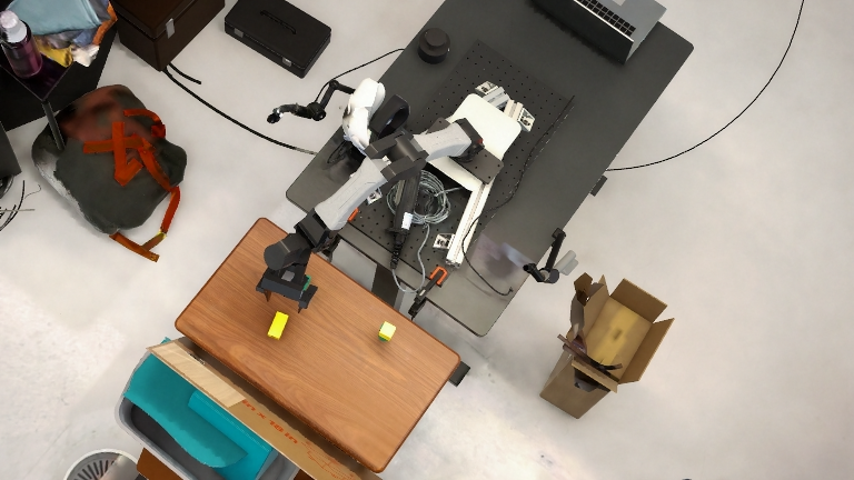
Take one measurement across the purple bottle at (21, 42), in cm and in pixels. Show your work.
True span ~ 8.6 cm
Opposite edges: (3, 51), (34, 37)
Span in the image = sqrt((34 - 3)**2 + (51 - 37)**2) = 34 px
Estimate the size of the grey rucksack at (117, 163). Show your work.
True span ~ 46.6 cm
Opposite edges: (62, 108), (172, 218)
Span in the image = sqrt((172 - 62)**2 + (218 - 108)**2) = 156 px
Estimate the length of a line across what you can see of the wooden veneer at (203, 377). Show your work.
True span ~ 21.8 cm
Opposite edges: (162, 345), (237, 403)
Span in the image = sqrt((237 - 162)**2 + (403 - 345)**2) = 95 px
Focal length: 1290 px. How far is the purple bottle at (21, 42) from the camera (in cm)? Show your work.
Depth = focal length * true span / span in the image = 1290 * 8.6 / 34 = 326.3 cm
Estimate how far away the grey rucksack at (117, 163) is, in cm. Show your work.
Depth = focal length * true span / span in the image = 1290 * 46.6 / 156 = 385.3 cm
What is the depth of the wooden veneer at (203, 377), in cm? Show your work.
Depth = focal length * true span / span in the image = 1290 * 21.8 / 95 = 296.0 cm
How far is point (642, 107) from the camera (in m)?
3.33
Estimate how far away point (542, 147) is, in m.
3.25
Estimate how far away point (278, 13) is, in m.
4.07
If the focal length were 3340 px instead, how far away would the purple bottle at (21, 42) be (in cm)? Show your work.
Depth = focal length * true span / span in the image = 3340 * 8.6 / 34 = 844.8 cm
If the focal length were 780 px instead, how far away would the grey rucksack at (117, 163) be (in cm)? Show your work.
Depth = focal length * true span / span in the image = 780 * 46.6 / 156 = 233.0 cm
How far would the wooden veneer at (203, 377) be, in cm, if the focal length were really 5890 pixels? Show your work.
Depth = focal length * true span / span in the image = 5890 * 21.8 / 95 = 1351.6 cm
